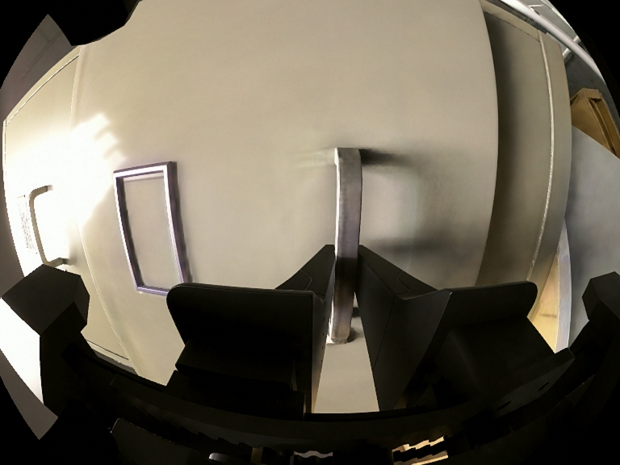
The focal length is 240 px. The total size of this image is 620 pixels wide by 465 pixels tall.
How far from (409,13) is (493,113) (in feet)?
0.238

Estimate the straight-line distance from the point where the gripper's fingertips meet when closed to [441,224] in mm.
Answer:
59

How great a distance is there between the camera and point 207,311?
0.127 feet

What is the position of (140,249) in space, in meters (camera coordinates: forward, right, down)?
(0.128, -0.112, 0.012)

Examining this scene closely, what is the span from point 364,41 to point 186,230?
140mm

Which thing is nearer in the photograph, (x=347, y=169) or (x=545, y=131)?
(x=347, y=169)

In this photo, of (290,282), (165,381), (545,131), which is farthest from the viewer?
(165,381)

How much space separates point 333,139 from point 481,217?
0.096 meters

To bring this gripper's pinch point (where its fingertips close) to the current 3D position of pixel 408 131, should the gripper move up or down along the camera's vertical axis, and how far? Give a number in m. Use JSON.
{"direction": "up", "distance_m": 0.060}

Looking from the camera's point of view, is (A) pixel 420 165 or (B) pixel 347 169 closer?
(B) pixel 347 169

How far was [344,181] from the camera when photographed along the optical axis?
0.082 metres

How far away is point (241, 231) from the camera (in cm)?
12.1

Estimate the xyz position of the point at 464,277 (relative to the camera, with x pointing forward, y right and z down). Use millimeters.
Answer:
(123, 96, 28)

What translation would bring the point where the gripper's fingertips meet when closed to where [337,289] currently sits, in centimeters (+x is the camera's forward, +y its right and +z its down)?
(-1.7, -0.4, 1.2)

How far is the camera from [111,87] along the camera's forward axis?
0.095 metres

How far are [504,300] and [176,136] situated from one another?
14.9 cm

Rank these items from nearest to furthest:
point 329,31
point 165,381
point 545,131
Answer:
1. point 329,31
2. point 545,131
3. point 165,381

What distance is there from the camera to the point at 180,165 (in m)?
0.111

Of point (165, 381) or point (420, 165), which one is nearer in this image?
point (420, 165)

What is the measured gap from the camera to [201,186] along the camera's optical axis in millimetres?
114

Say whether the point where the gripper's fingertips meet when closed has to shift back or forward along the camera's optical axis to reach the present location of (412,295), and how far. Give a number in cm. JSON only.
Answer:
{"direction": "back", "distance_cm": 5.4}

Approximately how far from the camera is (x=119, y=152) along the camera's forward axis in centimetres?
10.9

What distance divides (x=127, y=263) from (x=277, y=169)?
5.08 inches

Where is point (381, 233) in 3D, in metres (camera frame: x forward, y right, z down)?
(0.117, 0.037, 0.001)

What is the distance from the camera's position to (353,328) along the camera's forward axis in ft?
0.447

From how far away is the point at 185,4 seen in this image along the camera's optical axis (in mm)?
79

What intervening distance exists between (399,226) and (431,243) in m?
0.023
